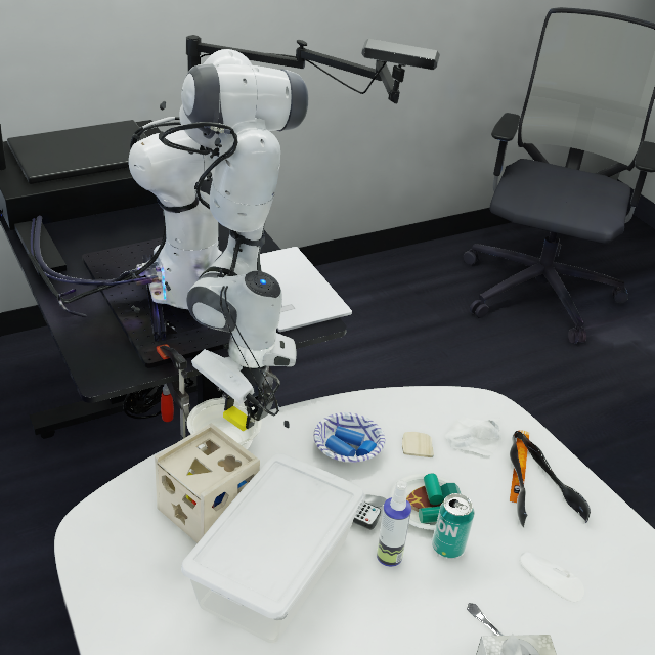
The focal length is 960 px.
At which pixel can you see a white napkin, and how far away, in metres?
[464, 430], 2.089 metres

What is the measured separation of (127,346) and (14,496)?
106.3 centimetres

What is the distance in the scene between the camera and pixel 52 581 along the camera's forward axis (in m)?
2.619

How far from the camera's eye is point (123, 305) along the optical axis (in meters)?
2.139

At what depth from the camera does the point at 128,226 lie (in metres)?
2.434

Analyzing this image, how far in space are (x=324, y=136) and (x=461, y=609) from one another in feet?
7.556

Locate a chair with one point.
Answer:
(524, 194)

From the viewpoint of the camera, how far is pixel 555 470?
6.693ft

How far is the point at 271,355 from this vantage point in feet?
6.001

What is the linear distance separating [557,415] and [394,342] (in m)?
0.661

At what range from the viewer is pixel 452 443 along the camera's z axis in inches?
81.45

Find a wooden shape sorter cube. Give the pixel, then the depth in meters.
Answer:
[218, 467], 1.789 meters

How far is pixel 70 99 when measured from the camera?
3094 millimetres

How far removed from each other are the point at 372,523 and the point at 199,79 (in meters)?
0.888

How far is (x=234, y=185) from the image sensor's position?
1.601 meters

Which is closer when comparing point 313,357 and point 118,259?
point 118,259

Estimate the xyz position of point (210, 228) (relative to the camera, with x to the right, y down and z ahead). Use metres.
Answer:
(-0.244, -0.205, 1.990)

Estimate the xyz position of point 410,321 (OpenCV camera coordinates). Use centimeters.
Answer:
(32.5, -2.2, 372.9)

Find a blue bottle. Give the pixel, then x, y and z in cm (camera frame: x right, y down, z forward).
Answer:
[393, 549], at (12.2, 40.9, 176.5)

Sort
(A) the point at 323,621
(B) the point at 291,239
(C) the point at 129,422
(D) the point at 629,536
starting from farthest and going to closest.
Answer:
(B) the point at 291,239, (C) the point at 129,422, (D) the point at 629,536, (A) the point at 323,621
